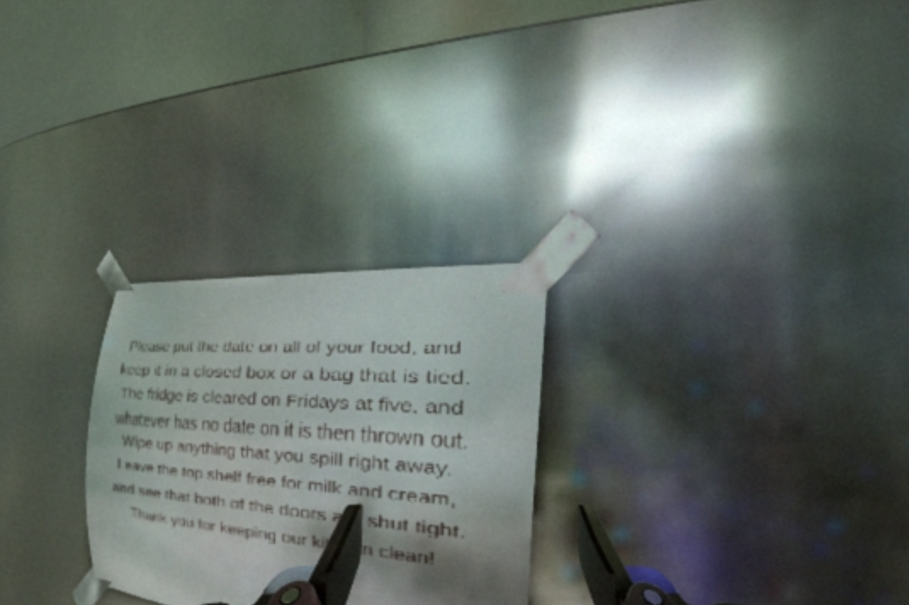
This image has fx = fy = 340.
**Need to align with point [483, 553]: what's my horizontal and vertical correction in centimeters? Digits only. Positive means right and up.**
0.7, -2.6

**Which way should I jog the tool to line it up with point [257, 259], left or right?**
left

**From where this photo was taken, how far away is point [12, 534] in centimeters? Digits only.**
25.5

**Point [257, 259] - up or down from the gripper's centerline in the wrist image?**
up

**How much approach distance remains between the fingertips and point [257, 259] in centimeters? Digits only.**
4.2

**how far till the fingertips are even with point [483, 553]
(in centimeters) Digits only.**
0.9

